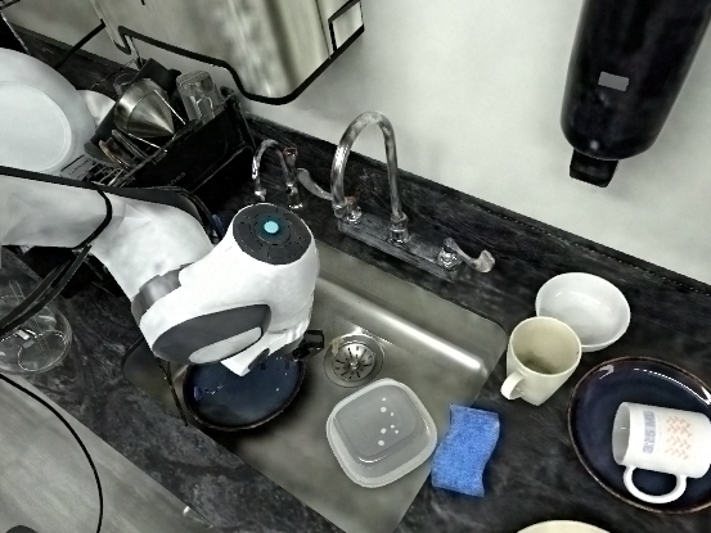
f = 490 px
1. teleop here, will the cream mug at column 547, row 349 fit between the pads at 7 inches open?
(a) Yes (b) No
a
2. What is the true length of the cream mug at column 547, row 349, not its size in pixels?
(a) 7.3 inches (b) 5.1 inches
b
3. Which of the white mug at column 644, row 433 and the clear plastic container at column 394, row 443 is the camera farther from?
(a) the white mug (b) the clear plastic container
b
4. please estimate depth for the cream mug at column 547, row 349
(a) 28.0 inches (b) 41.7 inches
a
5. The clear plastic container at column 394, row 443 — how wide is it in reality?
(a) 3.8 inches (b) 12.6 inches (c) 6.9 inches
c
